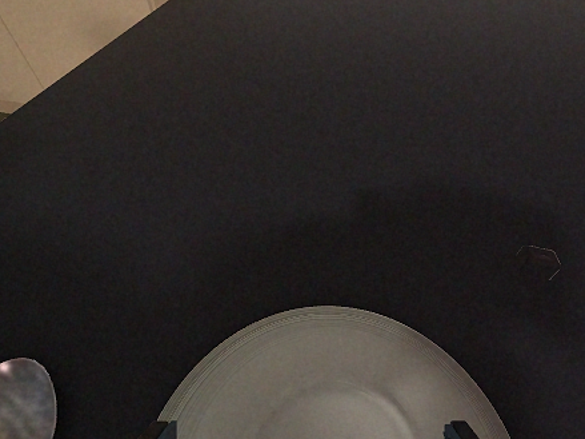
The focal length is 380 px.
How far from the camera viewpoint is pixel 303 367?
0.649 ft

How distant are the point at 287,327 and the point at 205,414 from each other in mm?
66

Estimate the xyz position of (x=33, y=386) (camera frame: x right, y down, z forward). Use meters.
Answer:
(-0.157, 0.103, 0.248)

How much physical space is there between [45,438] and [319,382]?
6.18 inches

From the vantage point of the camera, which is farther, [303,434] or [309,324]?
[309,324]

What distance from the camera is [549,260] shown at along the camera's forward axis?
264 millimetres

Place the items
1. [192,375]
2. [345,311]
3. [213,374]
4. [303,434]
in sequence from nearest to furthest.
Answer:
[303,434]
[213,374]
[192,375]
[345,311]

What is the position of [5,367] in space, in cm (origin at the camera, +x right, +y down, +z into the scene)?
(-17.7, 9.3, 25.3)

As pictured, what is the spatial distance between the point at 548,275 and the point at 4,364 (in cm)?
37.0

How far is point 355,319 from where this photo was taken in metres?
0.25

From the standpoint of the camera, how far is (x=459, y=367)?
9.25 inches

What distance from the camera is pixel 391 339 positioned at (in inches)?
8.82

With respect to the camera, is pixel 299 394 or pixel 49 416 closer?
pixel 299 394

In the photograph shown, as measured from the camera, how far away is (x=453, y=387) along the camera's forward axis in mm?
207

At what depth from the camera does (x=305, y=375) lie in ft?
0.63

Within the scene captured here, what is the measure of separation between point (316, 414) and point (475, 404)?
0.316 feet

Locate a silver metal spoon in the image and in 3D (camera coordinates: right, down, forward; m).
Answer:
(20, 424), at (-0.156, 0.119, 0.234)

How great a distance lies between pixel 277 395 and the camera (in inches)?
7.25
